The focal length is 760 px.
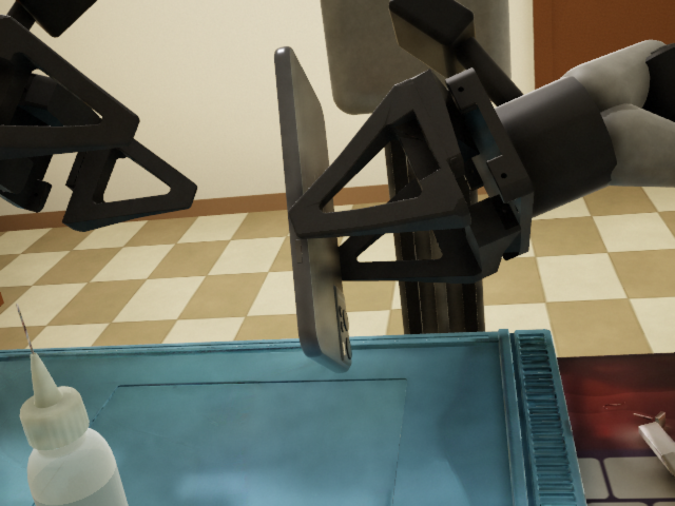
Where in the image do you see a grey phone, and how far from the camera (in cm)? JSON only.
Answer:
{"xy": [321, 323], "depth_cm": 34.4}

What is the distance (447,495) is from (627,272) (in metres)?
1.966

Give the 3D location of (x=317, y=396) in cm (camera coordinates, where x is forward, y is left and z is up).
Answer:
(46.1, 1.2, -8.7)

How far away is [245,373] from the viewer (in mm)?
495

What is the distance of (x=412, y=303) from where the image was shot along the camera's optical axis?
92.3 centimetres

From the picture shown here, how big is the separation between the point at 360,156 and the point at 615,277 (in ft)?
6.501

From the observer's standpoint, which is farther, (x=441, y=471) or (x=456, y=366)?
(x=456, y=366)

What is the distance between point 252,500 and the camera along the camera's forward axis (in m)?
0.385

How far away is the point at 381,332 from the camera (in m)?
2.039

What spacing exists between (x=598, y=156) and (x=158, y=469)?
0.920 ft

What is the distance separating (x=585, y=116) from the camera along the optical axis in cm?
34.1

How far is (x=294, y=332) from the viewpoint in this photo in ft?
6.891

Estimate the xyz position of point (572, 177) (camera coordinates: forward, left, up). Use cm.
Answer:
(34.8, -10.8, 3.5)

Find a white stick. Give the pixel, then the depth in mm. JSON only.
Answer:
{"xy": [658, 439], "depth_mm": 384}

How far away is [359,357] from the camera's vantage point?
49.4cm

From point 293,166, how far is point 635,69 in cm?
17.2

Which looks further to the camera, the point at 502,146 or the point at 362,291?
the point at 362,291

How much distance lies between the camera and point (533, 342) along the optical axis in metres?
0.483

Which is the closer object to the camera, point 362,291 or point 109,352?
point 109,352
